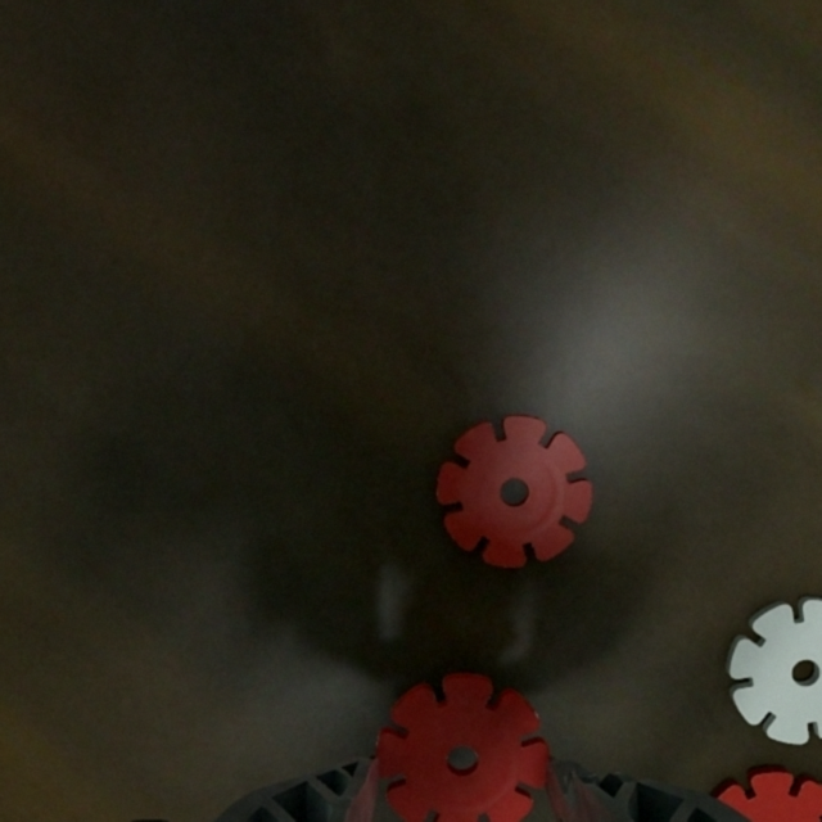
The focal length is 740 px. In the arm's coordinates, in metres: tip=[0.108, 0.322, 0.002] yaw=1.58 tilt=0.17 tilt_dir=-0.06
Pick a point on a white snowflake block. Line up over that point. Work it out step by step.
White snowflake block: at (799, 636)
Where the gripper would land: (455, 707)
Offset right in the image ≈ 0.072 m
Offset up in the image ≈ 0.018 m
Image right, in the arm's axes = (cos(yaw), sin(yaw)) = (cos(1.58), sin(1.58)) = (-0.009, 1.000)
Image up, in the arm's axes = (-sin(yaw), cos(yaw)) = (-1.000, -0.009)
Move = offset right × image right + offset up × image up = 0.072 × (-0.009, 1.000) + 0.018 × (-1.000, -0.009) = (-0.019, 0.072) m
Goal = tip + move = (0.108, 0.322) + (-0.019, 0.072) = (0.089, 0.394) m
Length of the move = √((-0.019)² + 0.072²) = 0.074 m
Lined up to begin with (within 0.02 m)? 0.074 ≥ 0.02, so no
